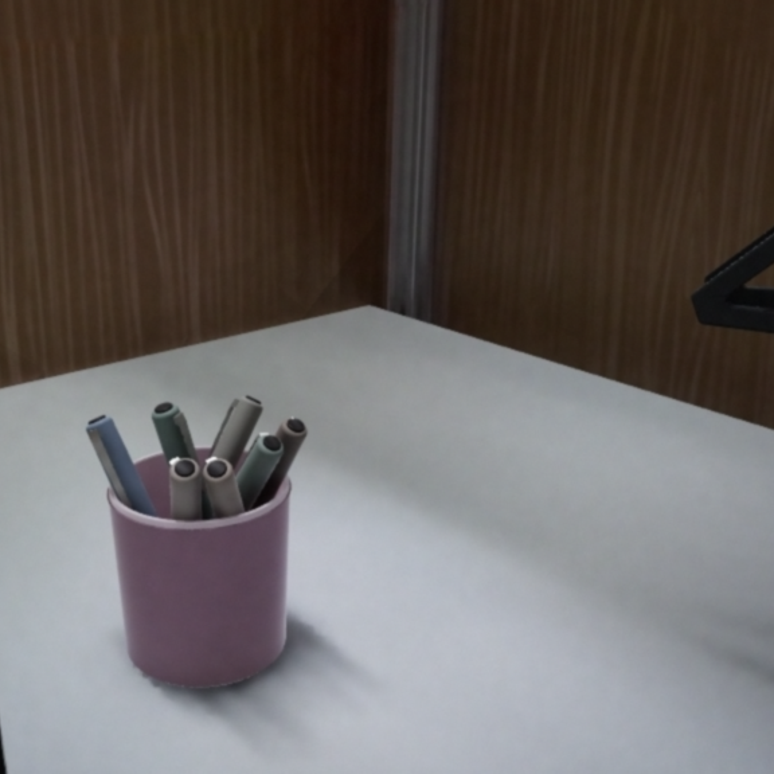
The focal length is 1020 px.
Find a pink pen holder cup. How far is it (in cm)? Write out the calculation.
Position in the image: (178, 594)
Opposite edges: (117, 567), (287, 573)
Apparent size = sqrt((287 - 117)^2 + (573 - 567)^2) = 170 px
Physical size ≈ 8.5 cm
Distance from the camera = focal length * physical size / apparent size = 1020 * 8.5 / 170 = 51.0 cm
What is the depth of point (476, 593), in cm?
59.0
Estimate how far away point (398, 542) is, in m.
0.647
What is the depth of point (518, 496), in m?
0.707
